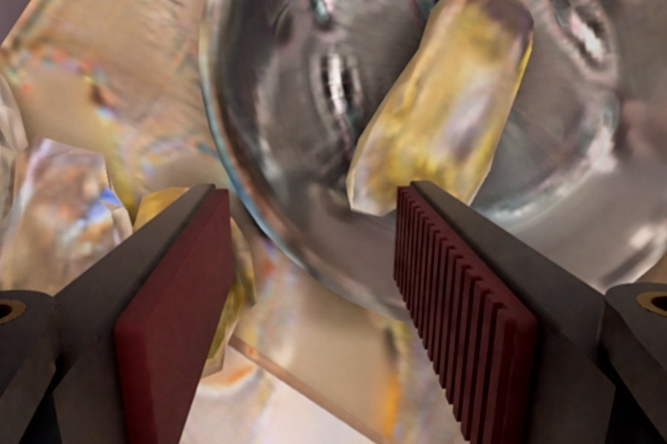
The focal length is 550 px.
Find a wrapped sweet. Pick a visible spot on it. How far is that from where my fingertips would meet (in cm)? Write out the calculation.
Where the fingertips would meet: pixel (313, 234), depth ≈ 12.3 cm
Wrapped sweet: pixel (458, 92), depth ≈ 15.4 cm
Forward = object depth - fingertip depth = 15.4 - 12.3 = 3.1 cm
Right of the fingertips ≈ 4.1 cm
Down from the fingertips ≈ -4.2 cm
Straight-line distance = sqrt(forward^2 + right^2 + down^2) = sqrt(3.1^2 + 4.1^2 + (-4.2)^2) = 6.6 cm
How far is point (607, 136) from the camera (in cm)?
17.0
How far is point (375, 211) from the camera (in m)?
0.153
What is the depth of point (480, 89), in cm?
15.5
